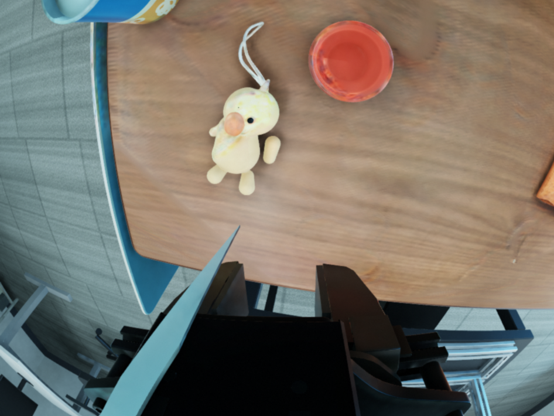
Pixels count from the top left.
which closer to fingertip, the red bowl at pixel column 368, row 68 or the yellow toy animal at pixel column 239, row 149
Reply in plain English. I'd say the yellow toy animal.
Tell me whether the spot at pixel column 526, row 284 is left or right of the end effector. Reply in plain English. Confirmed: right.
Gripper-to-spot at pixel column 412, row 65 alignment offset, please. Reply in plain English. Shift it 0.083 m to the right and 0.104 m up.
lateral delta fingertips to the spot at pixel column 498, row 239
Reply in plain English. Should be 0.196 m to the right.
vertical offset, wrist-cam image, gripper line to the spot at pixel column 526, row 284
Reply in plain English. About 0.095 m down.
if the hand moves 0.14 m straight ahead, does it still fall short of the spot at pixel column 498, row 239 No
